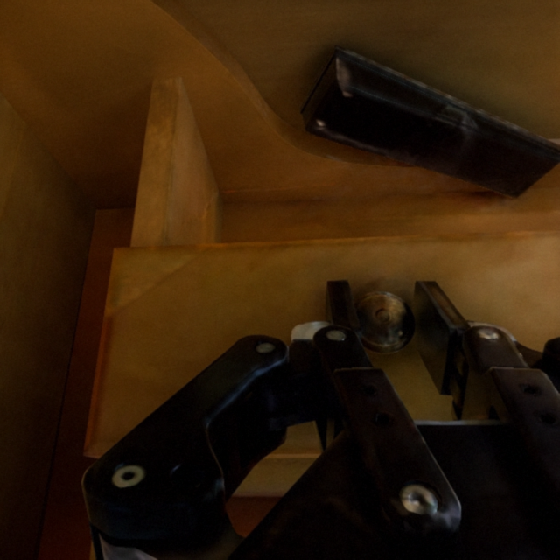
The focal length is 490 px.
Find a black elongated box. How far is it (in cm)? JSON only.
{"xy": [378, 92], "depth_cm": 29.8}
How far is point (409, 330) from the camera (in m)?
0.164
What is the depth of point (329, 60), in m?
0.297
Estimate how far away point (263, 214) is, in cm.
41.2
